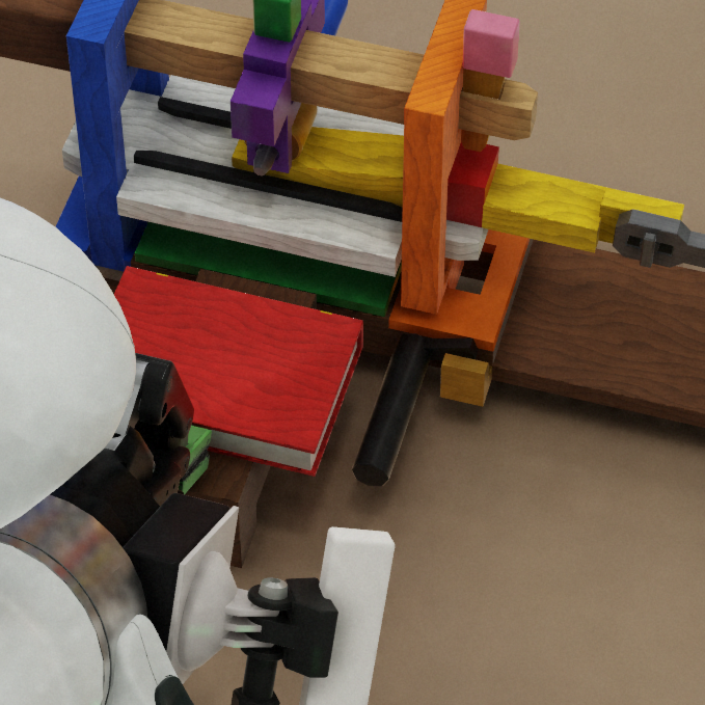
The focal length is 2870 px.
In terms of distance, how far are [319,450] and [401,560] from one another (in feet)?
0.211

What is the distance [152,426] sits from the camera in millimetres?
1102

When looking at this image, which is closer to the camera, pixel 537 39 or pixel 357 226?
pixel 357 226

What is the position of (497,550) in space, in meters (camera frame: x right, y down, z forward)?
(0.061, 0.083, 1.201)

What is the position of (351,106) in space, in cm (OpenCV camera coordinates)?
(0.0, -10.0, 116.5)

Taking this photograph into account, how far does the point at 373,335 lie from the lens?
1.234 m

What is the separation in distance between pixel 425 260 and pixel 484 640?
158mm

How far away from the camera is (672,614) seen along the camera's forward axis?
3.877 feet

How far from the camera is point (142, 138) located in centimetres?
122.9

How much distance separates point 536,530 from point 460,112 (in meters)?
0.182

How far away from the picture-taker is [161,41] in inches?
45.92

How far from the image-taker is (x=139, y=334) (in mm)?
1186

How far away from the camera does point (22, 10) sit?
1.169 meters

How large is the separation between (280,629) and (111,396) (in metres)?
0.185

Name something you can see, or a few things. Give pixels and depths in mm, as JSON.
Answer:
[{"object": "purple yoke", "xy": [268, 98], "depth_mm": 1145}, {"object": "black rod", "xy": [397, 408], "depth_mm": 1200}]

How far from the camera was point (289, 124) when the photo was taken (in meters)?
1.177
